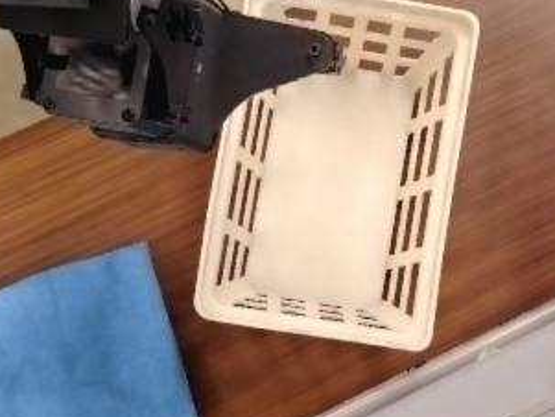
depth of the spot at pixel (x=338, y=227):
82.4 cm.
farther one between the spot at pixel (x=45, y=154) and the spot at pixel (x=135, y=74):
The spot at pixel (x=45, y=154).
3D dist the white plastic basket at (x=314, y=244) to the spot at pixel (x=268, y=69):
24.4 cm.
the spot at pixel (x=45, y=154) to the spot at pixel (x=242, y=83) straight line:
25.7 cm.
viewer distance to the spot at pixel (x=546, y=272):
82.5 cm.
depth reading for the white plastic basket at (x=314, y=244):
82.3 cm.
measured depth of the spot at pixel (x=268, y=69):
58.7 cm.
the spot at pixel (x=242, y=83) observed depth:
58.8 cm.
